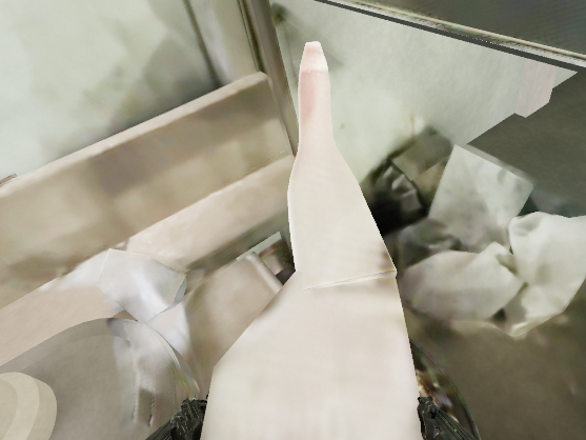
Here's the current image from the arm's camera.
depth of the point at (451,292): 69 centimetres
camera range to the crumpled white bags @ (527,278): 65 centimetres
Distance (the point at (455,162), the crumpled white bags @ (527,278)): 28 centimetres
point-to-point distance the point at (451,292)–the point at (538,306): 14 centimetres
